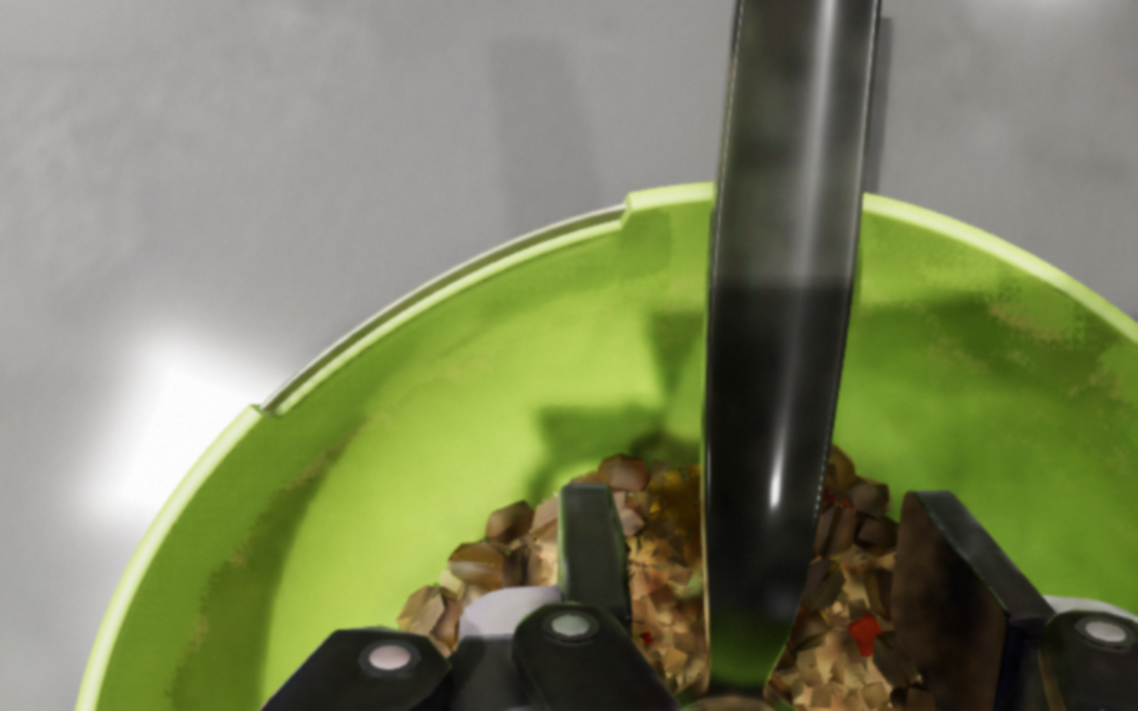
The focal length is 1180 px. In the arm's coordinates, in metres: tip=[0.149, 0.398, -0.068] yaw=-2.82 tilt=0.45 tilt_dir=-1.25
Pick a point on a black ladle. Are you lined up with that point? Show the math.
Black ladle: at (802, 144)
Going straight down, the gripper lands at: (733, 541)
Gap right in the image ≈ 0.006 m
Gap up in the image ≈ 0.057 m
Image right, in the arm's axes = (cos(yaw), sin(yaw)) = (cos(-2.82), sin(-2.82)) = (-0.949, -0.316)
Image up, in the arm's axes = (-sin(yaw), cos(yaw)) = (0.316, -0.949)
Move = gap right * image right + gap up * image up = 0.006 * (-0.949, -0.316) + 0.057 * (0.316, -0.949) = (0.012, -0.056) m
New position = tip + move = (0.149, 0.398) + (0.012, -0.056) = (0.161, 0.342) m
Length of the move = sqrt(0.012^2 + (-0.056)^2) = 0.057 m
Lined up (within 0.02 m)? 0.057 >= 0.02, so no
